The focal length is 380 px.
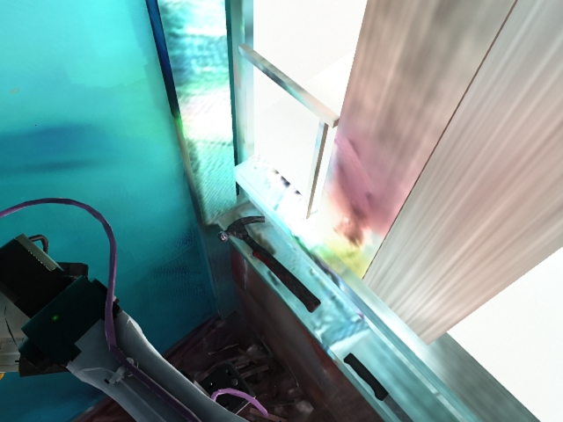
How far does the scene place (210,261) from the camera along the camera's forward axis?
121.0 cm

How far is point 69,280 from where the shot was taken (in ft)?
1.303

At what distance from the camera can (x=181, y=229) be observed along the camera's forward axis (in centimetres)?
104.9

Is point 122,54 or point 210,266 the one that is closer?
point 122,54

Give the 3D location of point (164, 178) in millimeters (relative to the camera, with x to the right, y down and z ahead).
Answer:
(-266, -75, 855)

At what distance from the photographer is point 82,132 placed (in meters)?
0.636

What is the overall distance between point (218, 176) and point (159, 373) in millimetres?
648

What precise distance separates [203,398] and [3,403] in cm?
104.8

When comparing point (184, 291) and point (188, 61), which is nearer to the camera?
point (188, 61)

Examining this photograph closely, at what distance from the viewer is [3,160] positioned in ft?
1.888

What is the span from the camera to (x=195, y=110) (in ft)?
2.373

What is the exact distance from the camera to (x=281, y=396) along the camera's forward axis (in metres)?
1.505

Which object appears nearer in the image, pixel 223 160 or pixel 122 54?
pixel 122 54

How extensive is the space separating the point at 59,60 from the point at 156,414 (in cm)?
49.3

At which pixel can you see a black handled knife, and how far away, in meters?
(382, 391), 0.815 meters

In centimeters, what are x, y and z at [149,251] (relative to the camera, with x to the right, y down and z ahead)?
(-35.4, 10.9, 101.0)

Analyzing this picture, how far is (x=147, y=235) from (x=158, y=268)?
0.599 ft

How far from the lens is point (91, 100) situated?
609mm
